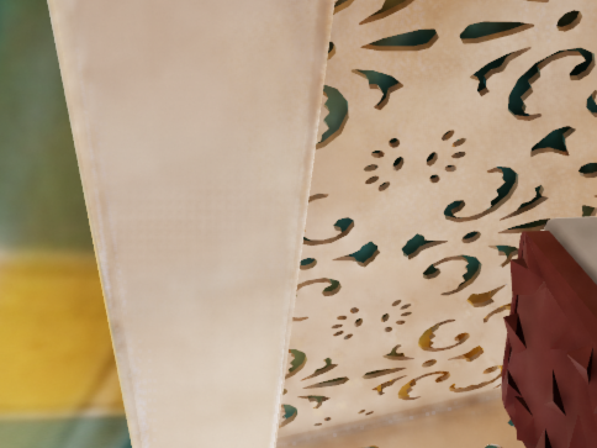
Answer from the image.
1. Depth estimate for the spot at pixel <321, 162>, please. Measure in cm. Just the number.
12.3
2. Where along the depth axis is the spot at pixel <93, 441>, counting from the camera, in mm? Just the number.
176
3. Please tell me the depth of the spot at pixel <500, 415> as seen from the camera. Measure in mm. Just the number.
208
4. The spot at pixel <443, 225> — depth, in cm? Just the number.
14.3
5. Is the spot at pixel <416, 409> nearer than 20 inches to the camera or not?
Yes
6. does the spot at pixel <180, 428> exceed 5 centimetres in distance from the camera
Yes
